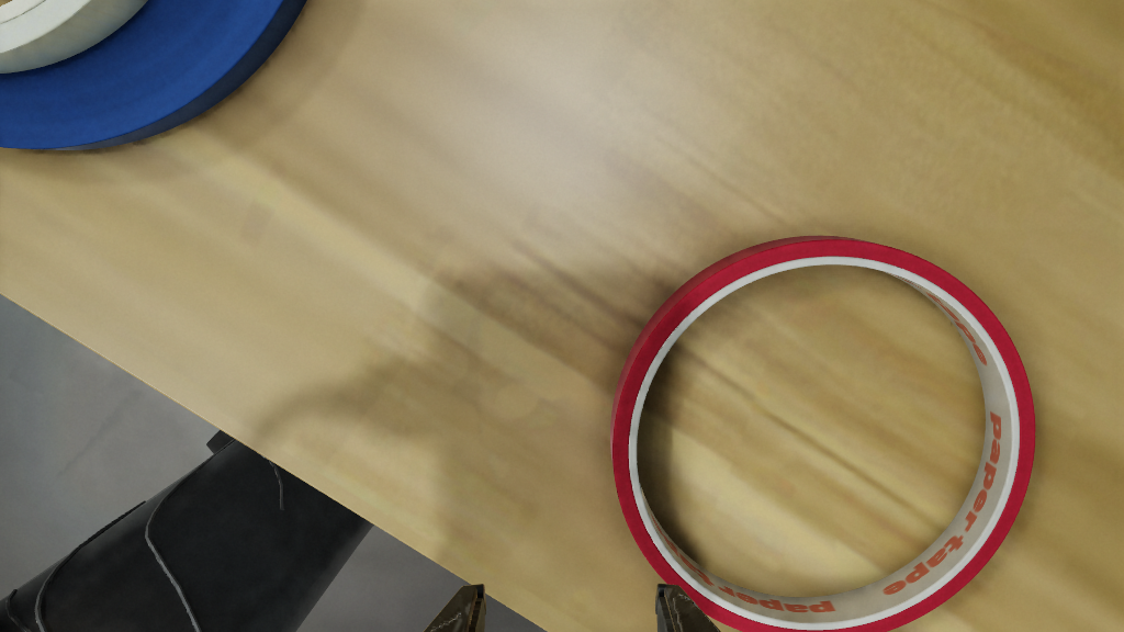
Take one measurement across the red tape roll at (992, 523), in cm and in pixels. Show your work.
Actual size ≈ 8.6 cm
Edge pixels: (610, 433), (1035, 433)
Size in the image = 1035 - 610 = 425 px
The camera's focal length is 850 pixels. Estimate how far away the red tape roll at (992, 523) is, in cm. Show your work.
Depth = focal length · actual size / size in the image = 850 · 8.6 / 425 = 17.2 cm
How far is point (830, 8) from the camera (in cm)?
17.1
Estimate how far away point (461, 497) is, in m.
0.19
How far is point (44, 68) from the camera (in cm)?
16.2
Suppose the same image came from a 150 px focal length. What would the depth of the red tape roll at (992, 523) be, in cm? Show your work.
Depth = focal length · actual size / size in the image = 150 · 8.6 / 425 = 3.0 cm
